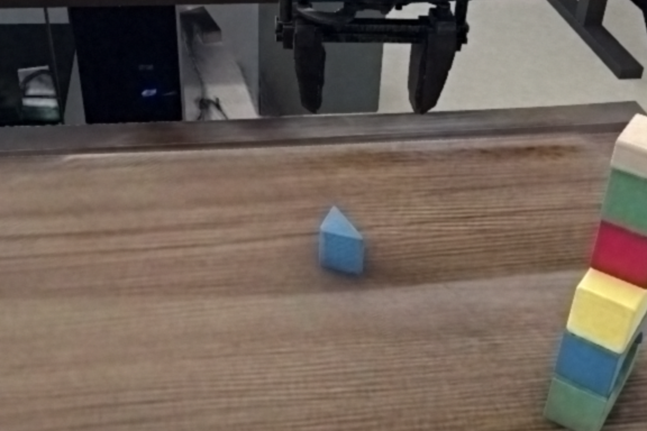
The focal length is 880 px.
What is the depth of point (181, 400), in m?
0.46
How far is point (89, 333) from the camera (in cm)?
49.2
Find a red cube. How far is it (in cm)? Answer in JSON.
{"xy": [640, 259], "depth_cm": 41.2}
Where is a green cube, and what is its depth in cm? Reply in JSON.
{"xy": [645, 202], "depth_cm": 39.5}
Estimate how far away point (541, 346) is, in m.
0.51
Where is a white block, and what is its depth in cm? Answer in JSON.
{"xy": [640, 150], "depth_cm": 38.2}
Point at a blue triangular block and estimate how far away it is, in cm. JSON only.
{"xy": [339, 249], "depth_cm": 54.3}
